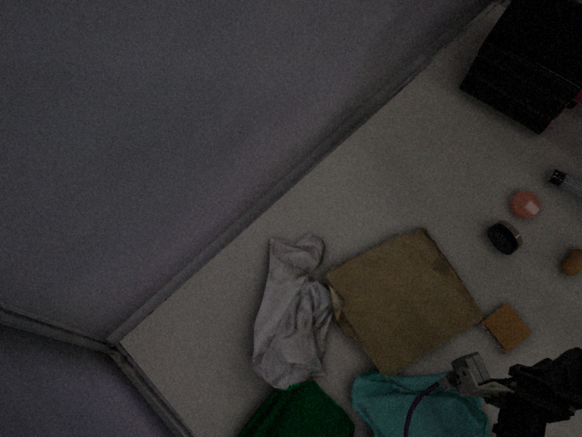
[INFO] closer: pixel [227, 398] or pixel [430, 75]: pixel [227, 398]
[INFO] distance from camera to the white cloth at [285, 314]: 981 mm
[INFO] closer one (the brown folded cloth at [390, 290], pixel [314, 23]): pixel [314, 23]
